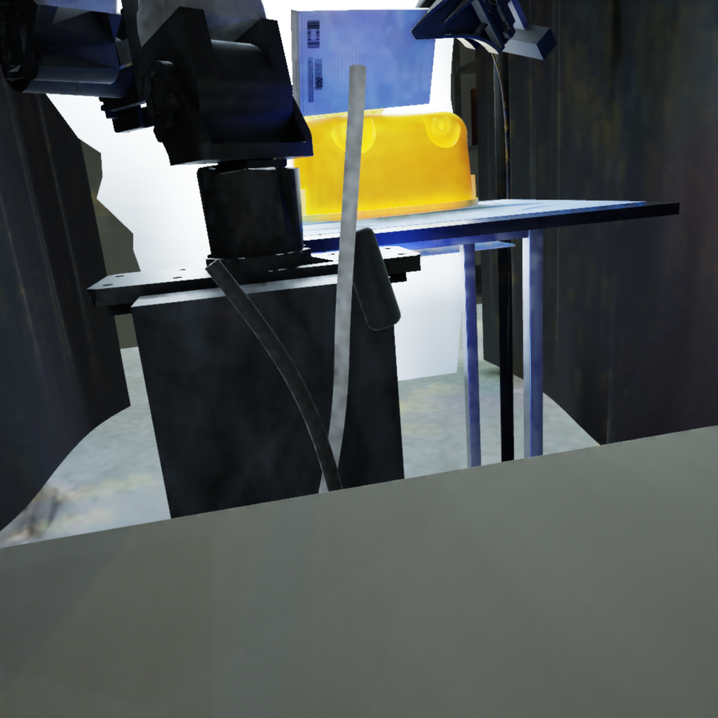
Who's closer to the camera, pixel column 122, row 85 or the thin rod at column 359, row 104? Answer in JSON.
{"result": "thin rod at column 359, row 104"}
Which one is deeper in the image, pixel column 15, row 65 or pixel column 444, row 198? Answer in JSON.
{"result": "pixel column 444, row 198"}
In this image, which is closer: pixel column 434, row 22 or pixel column 27, row 30? Answer in JSON.
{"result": "pixel column 27, row 30"}
